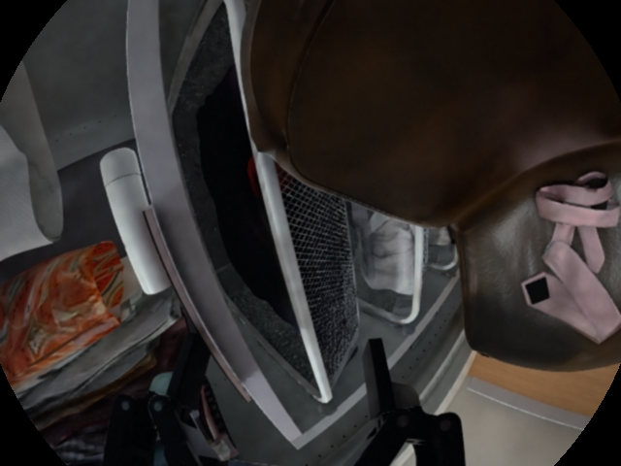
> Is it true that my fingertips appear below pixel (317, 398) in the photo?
No.
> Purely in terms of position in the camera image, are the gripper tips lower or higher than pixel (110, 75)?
In the camera image, the gripper tips appear lower than pixel (110, 75).
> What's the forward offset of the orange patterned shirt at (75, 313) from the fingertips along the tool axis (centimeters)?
Roughly 1.4 cm ahead of the tips.
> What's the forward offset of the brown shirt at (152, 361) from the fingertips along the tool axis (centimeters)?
Roughly 2.3 cm ahead of the tips.
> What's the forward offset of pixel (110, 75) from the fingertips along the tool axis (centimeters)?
Roughly 15.9 cm ahead of the tips.
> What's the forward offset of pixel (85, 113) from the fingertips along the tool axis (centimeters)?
Roughly 19.4 cm ahead of the tips.
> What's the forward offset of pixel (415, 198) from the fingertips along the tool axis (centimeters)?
Roughly 8.4 cm ahead of the tips.
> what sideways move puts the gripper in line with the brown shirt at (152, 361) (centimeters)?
That's 19.2 cm left.
